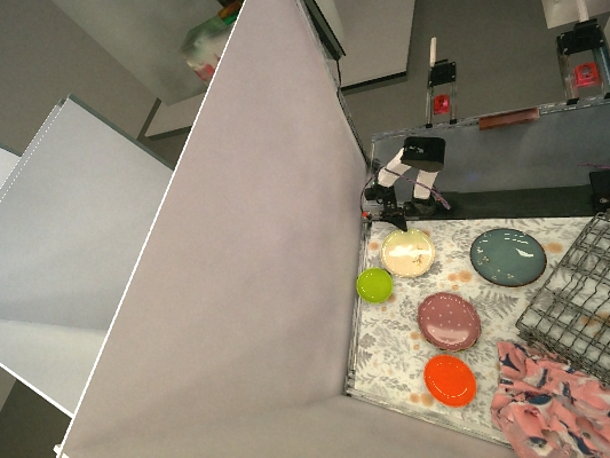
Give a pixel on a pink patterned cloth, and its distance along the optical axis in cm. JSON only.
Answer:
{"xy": [559, 396], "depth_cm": 72.4}

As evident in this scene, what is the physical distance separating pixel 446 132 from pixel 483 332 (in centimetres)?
89.9

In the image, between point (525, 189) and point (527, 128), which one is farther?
point (527, 128)

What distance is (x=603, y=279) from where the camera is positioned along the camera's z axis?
0.85 meters

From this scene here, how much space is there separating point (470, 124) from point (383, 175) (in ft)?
2.06

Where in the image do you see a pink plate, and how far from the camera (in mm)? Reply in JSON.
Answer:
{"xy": [440, 322], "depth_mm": 979}

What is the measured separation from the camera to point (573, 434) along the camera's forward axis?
2.275 feet

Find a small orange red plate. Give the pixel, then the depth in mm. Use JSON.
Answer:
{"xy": [444, 387], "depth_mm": 916}

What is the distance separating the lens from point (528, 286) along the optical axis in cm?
92.8

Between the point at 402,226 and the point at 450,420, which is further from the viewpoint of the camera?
the point at 402,226

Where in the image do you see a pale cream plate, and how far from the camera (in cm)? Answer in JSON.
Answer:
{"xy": [405, 259], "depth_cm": 113.0}

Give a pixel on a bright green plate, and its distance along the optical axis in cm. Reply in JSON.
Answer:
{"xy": [377, 283], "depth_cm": 115.6}

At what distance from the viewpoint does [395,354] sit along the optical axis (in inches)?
40.35

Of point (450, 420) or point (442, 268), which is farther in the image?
point (442, 268)

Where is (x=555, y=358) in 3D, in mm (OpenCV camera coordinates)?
(743, 376, 793)

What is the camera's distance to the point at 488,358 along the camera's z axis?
90.0 centimetres

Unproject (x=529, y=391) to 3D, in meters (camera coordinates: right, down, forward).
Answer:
(0.644, 0.452, 0.765)

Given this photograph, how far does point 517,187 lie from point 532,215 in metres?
0.13

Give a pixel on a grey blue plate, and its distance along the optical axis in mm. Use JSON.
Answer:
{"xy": [509, 254], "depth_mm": 971}

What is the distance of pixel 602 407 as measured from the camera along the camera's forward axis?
64.6cm

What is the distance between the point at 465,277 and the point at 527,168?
50.7 centimetres

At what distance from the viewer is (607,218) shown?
0.85m

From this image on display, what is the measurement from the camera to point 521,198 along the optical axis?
1.04 m
